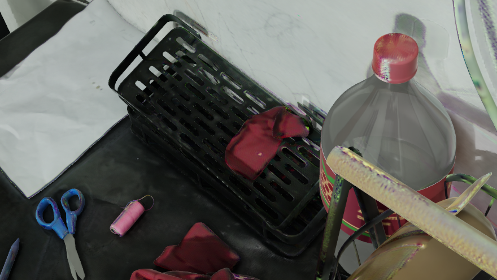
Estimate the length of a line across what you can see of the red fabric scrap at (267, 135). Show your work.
Physical size: about 10.3 cm
Edges: (229, 167), (294, 113)
Size in pixels = sqrt((294 - 229)^2 + (167 - 113)^2) = 85 px
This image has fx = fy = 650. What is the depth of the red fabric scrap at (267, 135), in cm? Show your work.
Distance = focal length * physical size / size in pixels = 650 * 10.3 / 85 = 78.8 cm
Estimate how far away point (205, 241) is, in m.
0.77
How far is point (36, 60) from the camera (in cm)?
99.1
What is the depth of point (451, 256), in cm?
45.2
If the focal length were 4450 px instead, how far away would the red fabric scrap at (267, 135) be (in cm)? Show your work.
Distance = focal length * physical size / size in pixels = 4450 * 10.3 / 85 = 539.2 cm
